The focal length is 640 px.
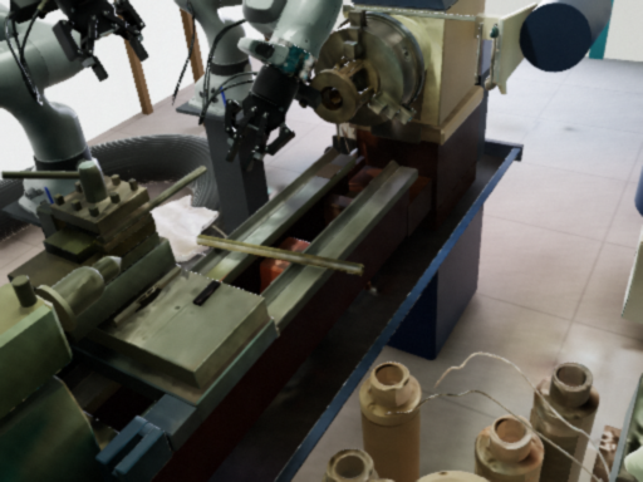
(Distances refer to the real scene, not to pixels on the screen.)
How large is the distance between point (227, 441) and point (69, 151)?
690 millimetres

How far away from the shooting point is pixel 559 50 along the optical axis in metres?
1.537

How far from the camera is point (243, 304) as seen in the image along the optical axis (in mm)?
1088

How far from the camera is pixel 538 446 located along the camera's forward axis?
121.5 centimetres

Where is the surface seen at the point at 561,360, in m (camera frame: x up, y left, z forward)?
(-0.394, -0.790, 2.097)

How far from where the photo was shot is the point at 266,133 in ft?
3.693

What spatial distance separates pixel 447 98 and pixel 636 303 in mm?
740

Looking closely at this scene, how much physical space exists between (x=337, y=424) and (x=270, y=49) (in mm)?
1267

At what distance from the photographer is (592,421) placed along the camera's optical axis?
4.227 ft

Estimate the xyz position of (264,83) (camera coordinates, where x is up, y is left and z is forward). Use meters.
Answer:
(0.267, 0.097, 1.082)

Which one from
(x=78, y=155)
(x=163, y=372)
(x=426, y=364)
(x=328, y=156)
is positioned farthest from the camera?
(x=426, y=364)

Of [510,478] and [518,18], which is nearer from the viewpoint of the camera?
[510,478]

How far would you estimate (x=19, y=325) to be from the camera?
782mm

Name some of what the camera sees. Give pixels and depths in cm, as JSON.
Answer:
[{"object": "light colored rod", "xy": [275, 255], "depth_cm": 130.8}, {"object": "lathe chuck", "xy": [368, 67], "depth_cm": 143.4}]

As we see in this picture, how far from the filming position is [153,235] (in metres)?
1.103

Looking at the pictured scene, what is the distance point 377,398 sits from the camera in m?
1.265

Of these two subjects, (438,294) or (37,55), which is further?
(438,294)

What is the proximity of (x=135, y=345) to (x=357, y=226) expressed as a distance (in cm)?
58.2
